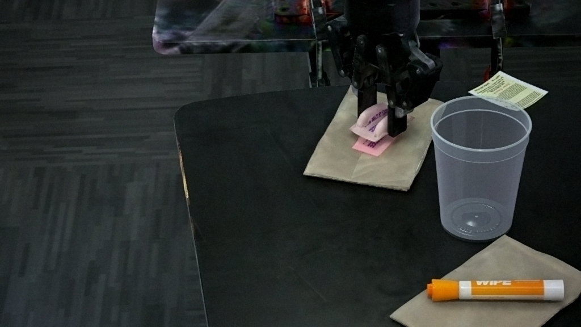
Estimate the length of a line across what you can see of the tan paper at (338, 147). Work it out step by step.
Physical span: about 4.4 cm
Opposite edges: (320, 140), (360, 156)
Span in pixels = sqrt((360 - 320)^2 + (156 - 140)^2) = 43 px
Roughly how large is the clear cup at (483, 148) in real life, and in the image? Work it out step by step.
Physical span: about 13.6 cm
Opposite edges: (478, 95), (493, 240)
Span in pixels = sqrt((493 - 478)^2 + (240 - 95)^2) = 146 px
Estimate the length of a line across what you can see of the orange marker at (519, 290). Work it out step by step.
Physical span: about 9.2 cm
Opposite edges: (459, 290), (563, 290)
Span in pixels = 563 - 459 = 104 px
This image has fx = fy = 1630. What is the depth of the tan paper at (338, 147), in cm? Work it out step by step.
Depth = focal length * physical span / span in pixels = 1630 * 4.4 / 43 = 166.8 cm
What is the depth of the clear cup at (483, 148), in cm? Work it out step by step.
Depth = focal length * physical span / span in pixels = 1630 * 13.6 / 146 = 151.8 cm
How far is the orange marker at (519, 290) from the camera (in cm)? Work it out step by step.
Depth = focal length * physical span / span in pixels = 1630 * 9.2 / 104 = 144.2 cm
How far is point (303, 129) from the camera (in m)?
1.691
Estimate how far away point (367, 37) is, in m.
1.603
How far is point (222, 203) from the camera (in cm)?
158.6
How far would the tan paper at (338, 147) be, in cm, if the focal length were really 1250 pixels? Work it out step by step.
Depth = focal length * physical span / span in pixels = 1250 * 4.4 / 43 = 127.9 cm
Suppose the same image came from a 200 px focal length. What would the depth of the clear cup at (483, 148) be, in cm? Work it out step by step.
Depth = focal length * physical span / span in pixels = 200 * 13.6 / 146 = 18.6 cm
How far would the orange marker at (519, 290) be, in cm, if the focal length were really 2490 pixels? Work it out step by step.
Depth = focal length * physical span / span in pixels = 2490 * 9.2 / 104 = 220.3 cm
